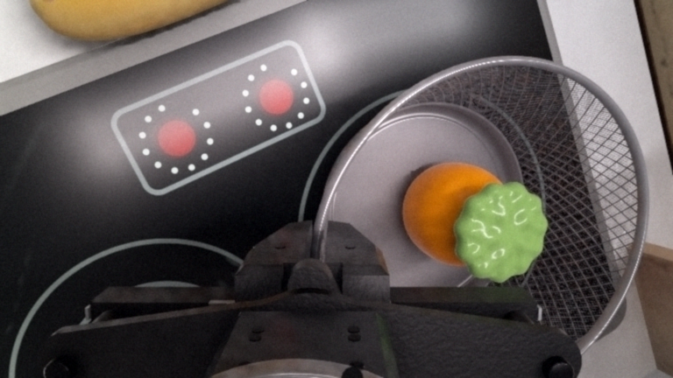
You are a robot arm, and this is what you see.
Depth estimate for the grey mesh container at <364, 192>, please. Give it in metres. 0.206 metres
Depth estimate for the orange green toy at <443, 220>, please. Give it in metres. 0.183 metres
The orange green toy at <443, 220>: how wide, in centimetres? 3.7 centimetres
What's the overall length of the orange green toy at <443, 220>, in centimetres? 5.3 centimetres
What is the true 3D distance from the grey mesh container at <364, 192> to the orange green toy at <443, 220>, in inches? 1.5 inches
